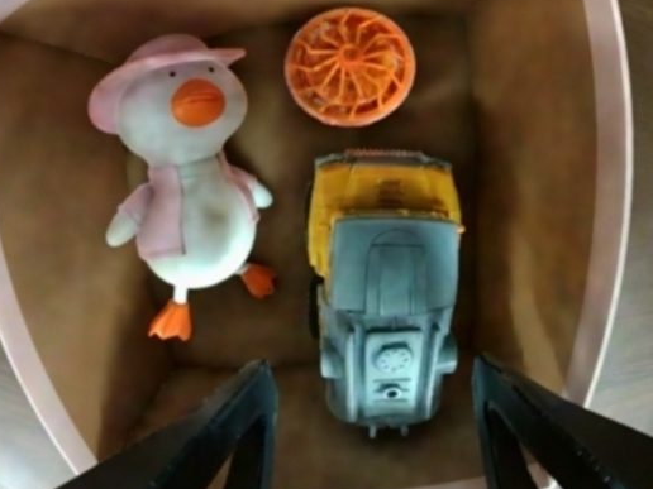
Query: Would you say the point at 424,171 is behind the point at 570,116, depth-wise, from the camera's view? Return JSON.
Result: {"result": true}
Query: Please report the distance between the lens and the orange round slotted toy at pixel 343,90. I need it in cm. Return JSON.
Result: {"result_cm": 12.8}
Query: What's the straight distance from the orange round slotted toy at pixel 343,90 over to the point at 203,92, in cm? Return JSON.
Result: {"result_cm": 5.4}
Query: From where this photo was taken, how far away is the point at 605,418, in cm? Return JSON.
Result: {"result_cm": 4.1}
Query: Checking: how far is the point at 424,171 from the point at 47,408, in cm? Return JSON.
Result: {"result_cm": 16.8}
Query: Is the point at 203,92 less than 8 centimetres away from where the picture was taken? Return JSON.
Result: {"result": false}
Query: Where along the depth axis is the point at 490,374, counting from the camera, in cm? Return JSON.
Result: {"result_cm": 7.5}
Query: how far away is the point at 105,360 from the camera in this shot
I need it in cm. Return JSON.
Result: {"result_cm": 13.1}
